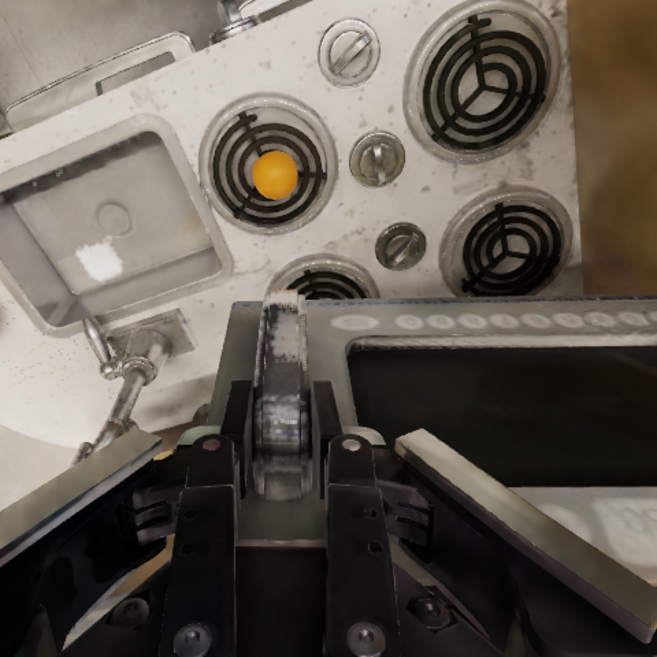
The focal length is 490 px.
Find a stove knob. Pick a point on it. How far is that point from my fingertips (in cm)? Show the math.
Where the fingertips would meet: at (281, 401), depth ≈ 17.1 cm
Stove knob: at (349, 58), depth ≈ 40.8 cm
Ahead = object depth − fingertip depth = 40.8 − 17.1 = 23.7 cm
Right of the fingertips ≈ 5.6 cm
Down from the fingertips ≈ -25.2 cm
Distance = √(ahead² + right² + down²) = √(23.7² + 5.6² + (-25.2)²) = 35.0 cm
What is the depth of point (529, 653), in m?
0.08
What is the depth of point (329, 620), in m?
0.07
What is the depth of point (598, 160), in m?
0.43
